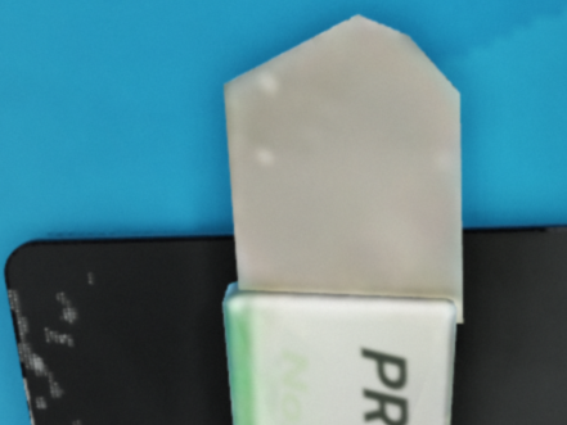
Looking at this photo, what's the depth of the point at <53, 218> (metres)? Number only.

0.110

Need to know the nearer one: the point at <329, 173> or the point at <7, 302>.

point at <329, 173>

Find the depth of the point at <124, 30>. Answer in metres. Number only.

0.102

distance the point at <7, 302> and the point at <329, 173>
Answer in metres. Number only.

0.048

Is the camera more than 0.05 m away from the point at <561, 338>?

Yes.

